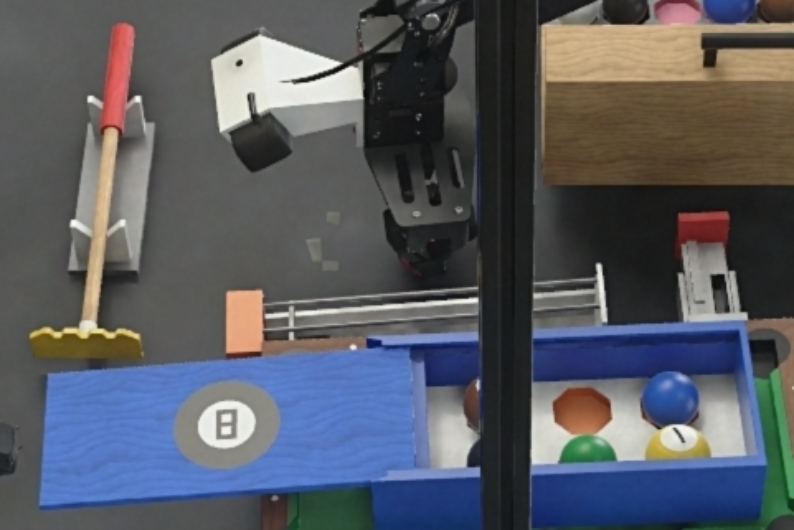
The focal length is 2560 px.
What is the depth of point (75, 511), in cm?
149.4
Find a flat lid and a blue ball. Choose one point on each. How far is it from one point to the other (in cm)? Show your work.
Flat lid: pixel (104, 415), depth ≈ 134.2 cm
Blue ball: pixel (671, 405), depth ≈ 133.0 cm
Difference across the image ≈ 29.5 cm
Depth difference = 134.2 − 133.0 = 1.2 cm
Straight-line distance = √(difference across the image² + depth difference²) = √(29.5² + 1.2²) = 29.5 cm
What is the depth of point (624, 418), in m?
1.347
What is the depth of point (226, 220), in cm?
162.8
